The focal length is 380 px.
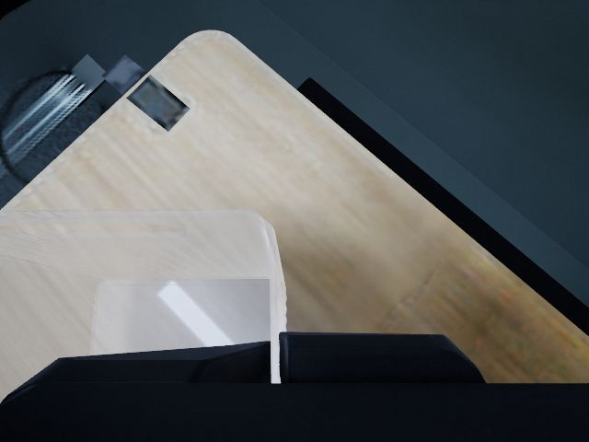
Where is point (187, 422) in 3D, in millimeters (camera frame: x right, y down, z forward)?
(-9, 17, 33)

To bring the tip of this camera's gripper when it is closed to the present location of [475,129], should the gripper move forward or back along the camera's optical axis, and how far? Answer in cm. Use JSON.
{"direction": "forward", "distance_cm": 73.8}

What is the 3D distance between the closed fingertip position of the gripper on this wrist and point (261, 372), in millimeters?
31

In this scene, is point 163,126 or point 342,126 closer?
point 163,126

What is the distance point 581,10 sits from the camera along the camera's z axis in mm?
890

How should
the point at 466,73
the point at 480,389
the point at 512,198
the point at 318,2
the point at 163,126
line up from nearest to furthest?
the point at 480,389, the point at 163,126, the point at 512,198, the point at 466,73, the point at 318,2

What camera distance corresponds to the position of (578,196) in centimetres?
80.7

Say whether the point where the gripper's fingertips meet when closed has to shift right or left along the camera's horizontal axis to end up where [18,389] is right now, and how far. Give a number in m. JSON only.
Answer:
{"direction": "left", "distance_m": 0.022}

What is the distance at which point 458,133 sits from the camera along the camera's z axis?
2.792ft

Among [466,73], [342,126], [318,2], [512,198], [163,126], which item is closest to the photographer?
[163,126]

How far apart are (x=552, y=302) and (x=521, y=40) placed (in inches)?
34.30

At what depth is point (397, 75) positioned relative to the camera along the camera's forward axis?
889 mm

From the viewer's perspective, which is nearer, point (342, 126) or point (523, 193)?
point (342, 126)

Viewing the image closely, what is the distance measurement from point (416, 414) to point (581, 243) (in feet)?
3.139

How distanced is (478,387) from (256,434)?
2.1 cm

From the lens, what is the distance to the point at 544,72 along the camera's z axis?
86.6 centimetres

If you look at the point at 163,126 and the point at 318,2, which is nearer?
the point at 163,126

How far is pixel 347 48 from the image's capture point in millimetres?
911

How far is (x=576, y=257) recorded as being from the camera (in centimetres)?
78.3

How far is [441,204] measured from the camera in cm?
26.9

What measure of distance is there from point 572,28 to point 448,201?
92.8 centimetres

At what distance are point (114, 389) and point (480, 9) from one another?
44.07 inches

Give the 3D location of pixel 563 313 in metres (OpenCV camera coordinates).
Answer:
(0.178, 0.061, 0.250)

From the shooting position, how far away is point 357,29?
91.9 cm

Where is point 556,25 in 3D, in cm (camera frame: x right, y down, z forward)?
(61.6, -46.0, 88.7)

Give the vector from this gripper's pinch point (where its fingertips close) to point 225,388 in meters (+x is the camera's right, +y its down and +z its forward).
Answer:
(-0.001, -0.025, -0.077)

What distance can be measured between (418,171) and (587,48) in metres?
0.912
